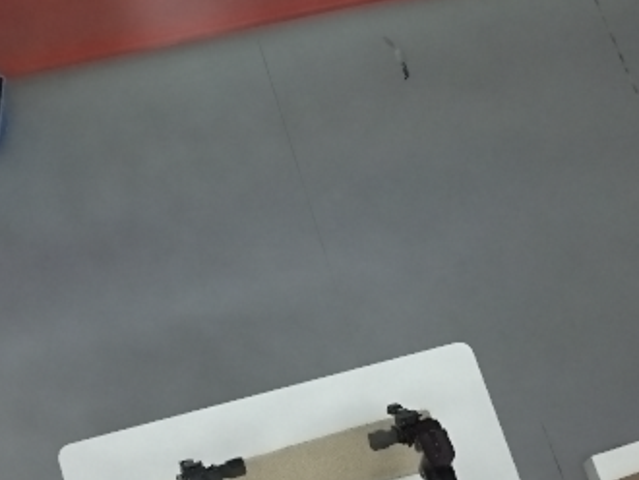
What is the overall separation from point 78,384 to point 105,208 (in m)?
0.631

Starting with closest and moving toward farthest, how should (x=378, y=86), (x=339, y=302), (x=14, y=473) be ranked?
(x=14, y=473), (x=339, y=302), (x=378, y=86)

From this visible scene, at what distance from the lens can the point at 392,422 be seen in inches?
175.42

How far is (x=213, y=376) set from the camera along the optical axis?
5.266 meters

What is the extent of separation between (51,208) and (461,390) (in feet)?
5.449

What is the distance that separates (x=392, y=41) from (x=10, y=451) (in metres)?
2.019

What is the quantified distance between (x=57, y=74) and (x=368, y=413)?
1.891 m

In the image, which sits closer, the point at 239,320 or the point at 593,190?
the point at 239,320

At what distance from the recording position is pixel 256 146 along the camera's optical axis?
5.630 metres

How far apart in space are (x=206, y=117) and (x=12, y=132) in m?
0.667

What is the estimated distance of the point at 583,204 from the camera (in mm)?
5718

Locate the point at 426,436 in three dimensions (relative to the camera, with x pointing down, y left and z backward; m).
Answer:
(0.497, -0.272, -4.110)

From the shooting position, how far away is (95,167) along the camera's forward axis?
18.081ft

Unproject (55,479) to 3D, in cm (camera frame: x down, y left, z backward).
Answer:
(75.0, 82.9, -505.4)

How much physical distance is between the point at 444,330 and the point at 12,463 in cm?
149.0

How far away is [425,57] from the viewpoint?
231.14 inches

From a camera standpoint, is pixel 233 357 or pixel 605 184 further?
pixel 605 184

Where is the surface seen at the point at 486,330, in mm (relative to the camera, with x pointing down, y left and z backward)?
(303, -562, -5470)

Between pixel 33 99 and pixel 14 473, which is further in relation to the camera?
pixel 33 99

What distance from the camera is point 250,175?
5.581 m

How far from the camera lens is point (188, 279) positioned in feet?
17.690

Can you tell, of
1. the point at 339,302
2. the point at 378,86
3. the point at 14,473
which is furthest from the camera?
the point at 378,86

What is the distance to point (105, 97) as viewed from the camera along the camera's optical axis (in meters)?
5.624
